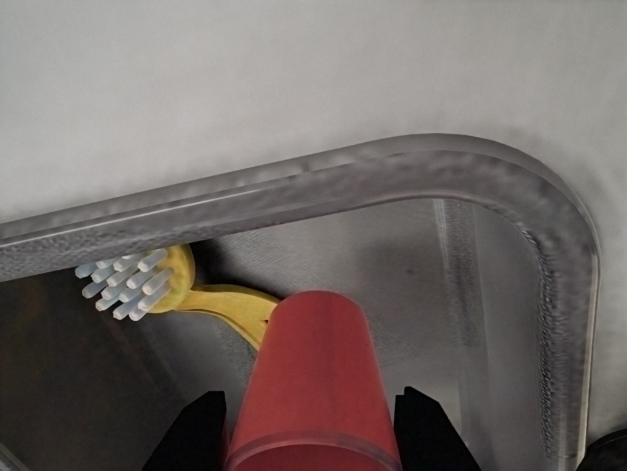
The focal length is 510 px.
Between point column 285, row 210 and point column 255, row 374, which is at greater depth?
=> point column 255, row 374
Compute the depth of point column 2, row 312 in camera coordinates.
=> approx. 16.3 centimetres
Tell me: point column 357, row 154 or point column 529, row 352, which is nearer the camera?
=> point column 357, row 154
Estimate depth: point column 461, row 60.
=> approx. 9.0 centimetres
Tell me if point column 21, row 197 is nearer to the camera than 20 centimetres. (yes/no)
=> yes
